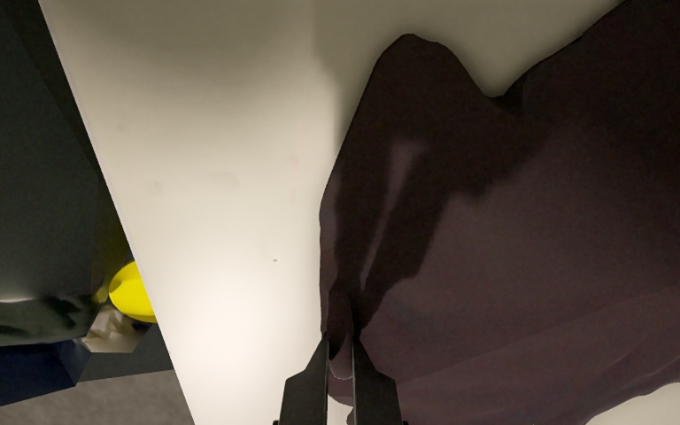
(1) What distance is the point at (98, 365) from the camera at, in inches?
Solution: Maybe 44.7 in.
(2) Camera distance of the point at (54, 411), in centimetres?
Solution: That's 119.1 cm.
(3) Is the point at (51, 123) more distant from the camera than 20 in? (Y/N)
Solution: Y
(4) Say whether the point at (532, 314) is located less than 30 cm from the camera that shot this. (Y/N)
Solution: Y
